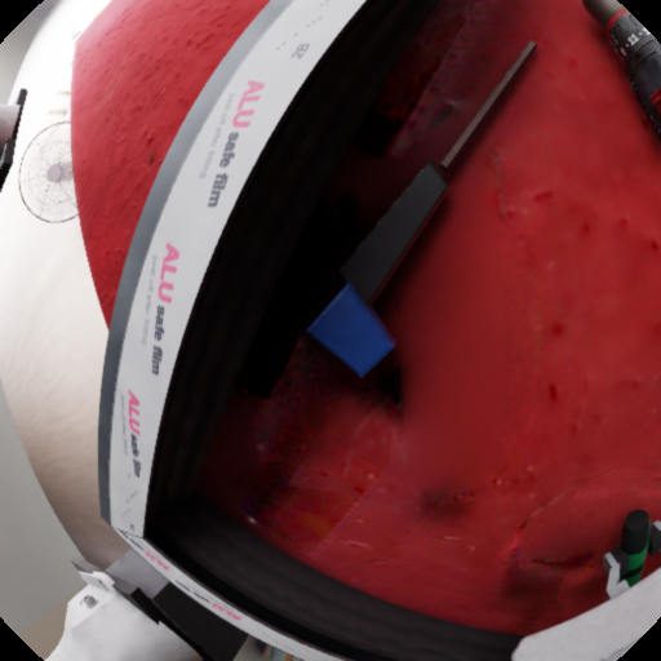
The depth of the point at (x=125, y=266) is 10 centimeters.
The camera is separated from the point at (x=294, y=150) by 10 centimeters.
The camera sees the point at (x=242, y=294) at a depth of 13 centimeters.
The distance between the lens and the point at (x=400, y=231) is 11 centimeters.
